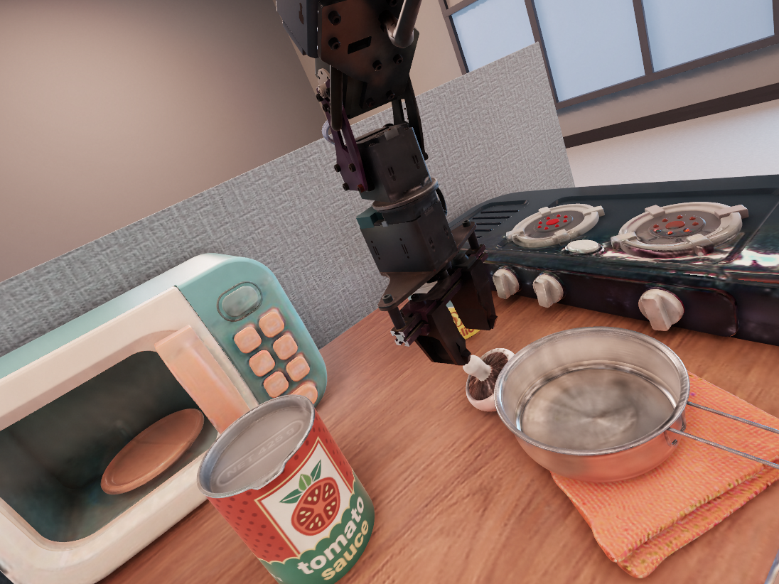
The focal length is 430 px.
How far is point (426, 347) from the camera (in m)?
0.267
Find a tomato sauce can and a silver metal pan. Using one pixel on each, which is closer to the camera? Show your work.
Tomato sauce can: at (293, 526), depth ≈ 20.8 cm
Silver metal pan: at (562, 381), depth ≈ 27.6 cm
Depths: 20.8 < 27.6
Closer: tomato sauce can
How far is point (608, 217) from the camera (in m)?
0.392
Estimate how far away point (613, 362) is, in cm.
26.9
